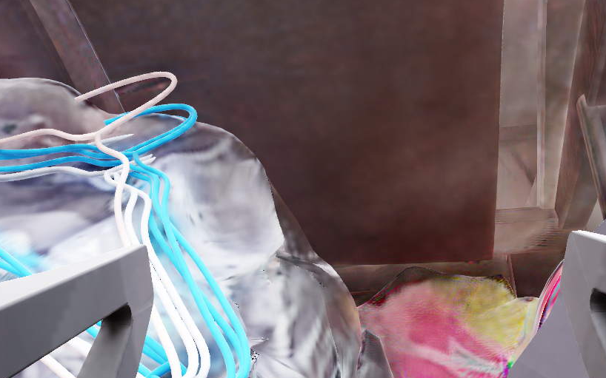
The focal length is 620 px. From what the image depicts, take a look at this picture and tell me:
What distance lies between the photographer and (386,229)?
0.647m

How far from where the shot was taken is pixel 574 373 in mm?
333

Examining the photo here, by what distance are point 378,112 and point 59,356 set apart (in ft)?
1.073

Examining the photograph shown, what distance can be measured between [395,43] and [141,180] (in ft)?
0.751

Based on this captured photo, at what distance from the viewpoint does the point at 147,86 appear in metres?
0.553

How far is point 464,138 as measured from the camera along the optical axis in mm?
560

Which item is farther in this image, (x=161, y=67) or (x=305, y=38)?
(x=161, y=67)

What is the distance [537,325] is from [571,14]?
0.273 meters

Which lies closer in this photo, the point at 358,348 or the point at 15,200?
the point at 15,200

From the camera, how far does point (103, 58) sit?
21.17 inches

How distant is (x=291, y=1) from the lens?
1.582 ft

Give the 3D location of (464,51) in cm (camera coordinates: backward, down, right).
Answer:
(-50.3, -11.3, 13.2)

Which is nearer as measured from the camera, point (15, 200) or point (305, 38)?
point (15, 200)

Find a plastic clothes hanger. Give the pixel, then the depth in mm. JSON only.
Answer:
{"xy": [15, 138], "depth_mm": 468}

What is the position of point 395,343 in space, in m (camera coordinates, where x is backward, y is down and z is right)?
(-0.616, 0.156, 0.093)

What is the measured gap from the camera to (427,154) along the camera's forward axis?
0.574m

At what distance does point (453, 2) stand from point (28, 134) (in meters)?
0.337

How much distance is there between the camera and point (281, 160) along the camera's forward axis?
0.595 m
